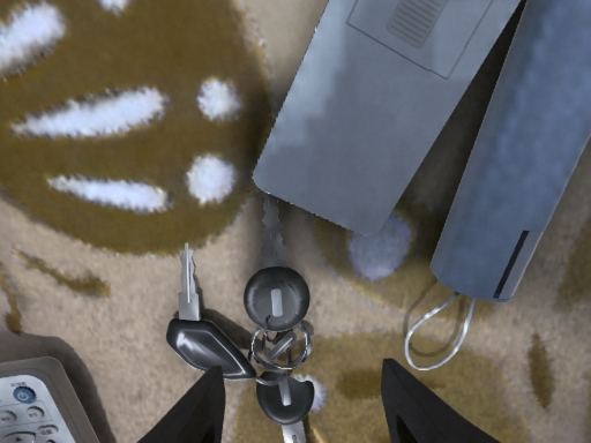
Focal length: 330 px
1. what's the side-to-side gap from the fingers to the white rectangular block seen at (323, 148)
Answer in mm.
Right by 7 millimetres.
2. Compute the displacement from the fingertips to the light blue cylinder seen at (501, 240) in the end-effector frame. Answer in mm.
Right by 68 millimetres, up by 36 millimetres and forward by 21 millimetres.
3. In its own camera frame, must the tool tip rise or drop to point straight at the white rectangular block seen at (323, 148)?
Up.
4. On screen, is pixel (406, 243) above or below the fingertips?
Above.
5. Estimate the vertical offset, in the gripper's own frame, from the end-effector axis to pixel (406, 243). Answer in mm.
Up by 22 millimetres.
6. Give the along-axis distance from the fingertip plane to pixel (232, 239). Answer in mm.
48 millimetres.
